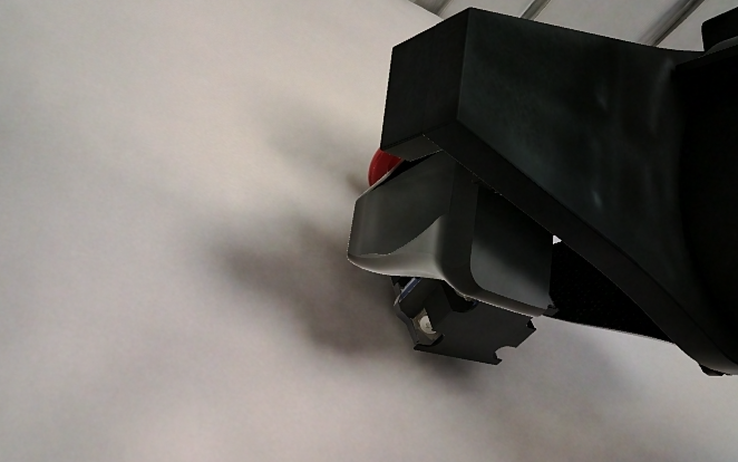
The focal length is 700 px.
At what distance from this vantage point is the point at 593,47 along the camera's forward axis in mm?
120

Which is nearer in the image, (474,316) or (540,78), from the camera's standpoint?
(540,78)

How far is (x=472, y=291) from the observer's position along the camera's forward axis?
126mm

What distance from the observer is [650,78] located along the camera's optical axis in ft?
0.42

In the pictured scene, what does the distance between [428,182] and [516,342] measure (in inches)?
2.66

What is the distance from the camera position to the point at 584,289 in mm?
219

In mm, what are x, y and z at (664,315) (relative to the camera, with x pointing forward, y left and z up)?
(129, -54, -15)

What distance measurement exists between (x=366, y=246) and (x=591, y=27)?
51.2cm

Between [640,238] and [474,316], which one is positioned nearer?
[640,238]

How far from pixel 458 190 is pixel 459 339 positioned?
8.1 cm

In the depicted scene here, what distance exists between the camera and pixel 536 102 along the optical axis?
0.361ft

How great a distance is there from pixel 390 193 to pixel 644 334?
0.08 m

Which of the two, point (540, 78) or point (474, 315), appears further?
point (474, 315)

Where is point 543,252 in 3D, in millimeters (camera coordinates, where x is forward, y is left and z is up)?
(136, -34, -4)

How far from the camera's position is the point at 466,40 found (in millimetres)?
103

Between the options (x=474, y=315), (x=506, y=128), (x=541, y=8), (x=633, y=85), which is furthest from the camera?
(x=541, y=8)

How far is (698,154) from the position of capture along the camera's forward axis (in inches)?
5.02

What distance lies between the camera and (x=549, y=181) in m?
0.11

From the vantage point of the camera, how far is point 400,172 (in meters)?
0.18

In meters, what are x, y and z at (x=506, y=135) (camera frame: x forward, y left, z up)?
(0.105, -0.021, 0.014)

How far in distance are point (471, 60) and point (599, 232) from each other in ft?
0.12

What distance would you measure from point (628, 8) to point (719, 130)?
0.54m

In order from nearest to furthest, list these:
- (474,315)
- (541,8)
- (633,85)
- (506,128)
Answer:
(506,128) < (633,85) < (474,315) < (541,8)
